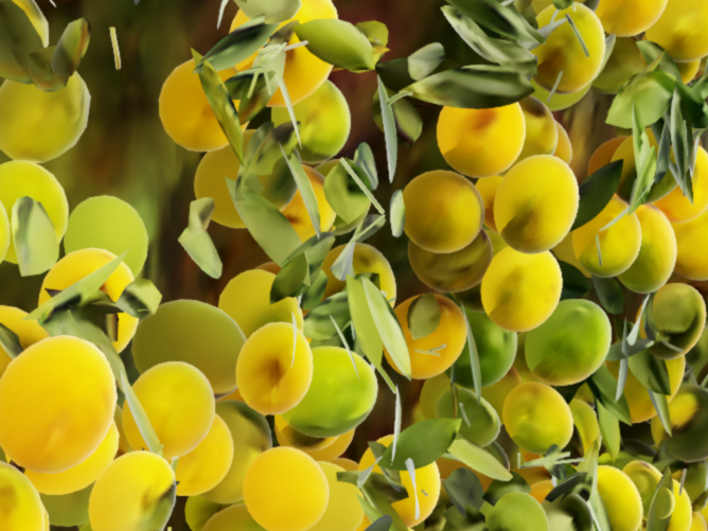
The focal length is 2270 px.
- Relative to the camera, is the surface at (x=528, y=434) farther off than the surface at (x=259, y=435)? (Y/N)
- Y
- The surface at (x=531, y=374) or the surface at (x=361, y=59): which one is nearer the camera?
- The surface at (x=361, y=59)
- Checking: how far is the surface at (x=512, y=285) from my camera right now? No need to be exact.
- 146 centimetres
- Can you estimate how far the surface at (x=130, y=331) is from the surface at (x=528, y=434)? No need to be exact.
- 44 centimetres
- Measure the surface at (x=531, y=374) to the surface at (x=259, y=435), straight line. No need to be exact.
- 34 centimetres
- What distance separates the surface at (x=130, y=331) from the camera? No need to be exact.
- 121 centimetres
